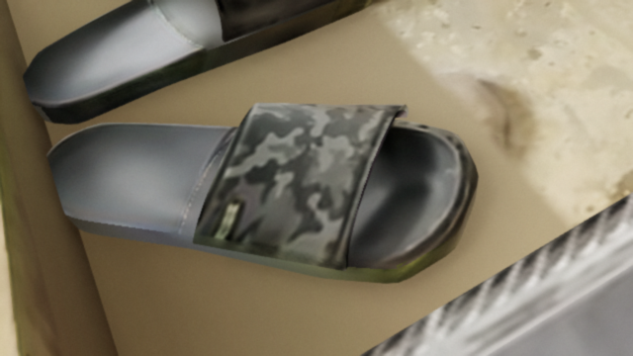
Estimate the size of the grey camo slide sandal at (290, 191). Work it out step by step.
Actual size ≈ 27.8 cm
Endpoints: (56, 188), (476, 195)
Apparent size = √((476 − 56)² + (195 − 188)²) = 420 px
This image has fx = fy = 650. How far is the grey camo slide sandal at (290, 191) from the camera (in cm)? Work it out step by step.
Depth = focal length × actual size ÷ apparent size = 650 × 27.8 ÷ 420 = 43.0 cm
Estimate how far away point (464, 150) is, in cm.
41.5
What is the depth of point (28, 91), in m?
0.50
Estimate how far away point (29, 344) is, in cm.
27.6
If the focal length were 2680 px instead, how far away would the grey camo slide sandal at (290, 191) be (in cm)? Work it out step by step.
Depth = focal length × actual size ÷ apparent size = 2680 × 27.8 ÷ 420 = 177.4 cm
